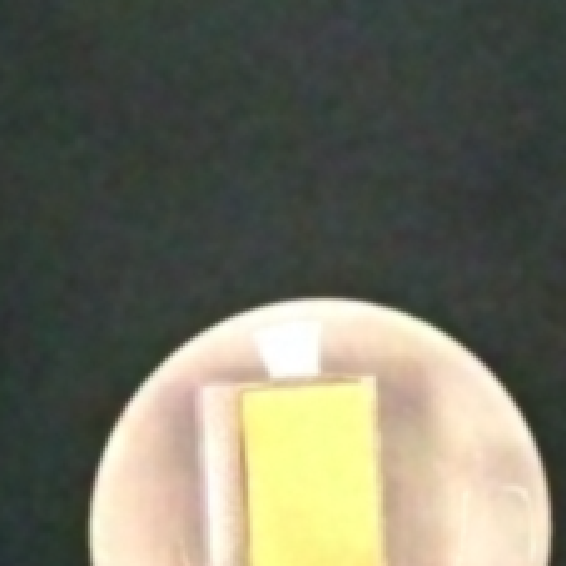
With the yellow-orange rectangular block @ (316, 474) set to zero depth, the spot at (356, 161) sits at 43 millimetres.
The spot at (31, 206) lies at roughly 267 millimetres from the camera.
The yellow-orange rectangular block @ (316, 474) and the spot at (504, 6) sit about 116 millimetres from each other.
The photo places the spot at (504, 6) at a depth of 271 millimetres.
Seen from the camera, the spot at (537, 126) lies at a depth of 271 millimetres.
The distance from the spot at (356, 161) to the spot at (56, 136) is 66 millimetres.
In the real scene, the spot at (31, 206) and the spot at (11, 349) are separated by 31 millimetres, point to point.
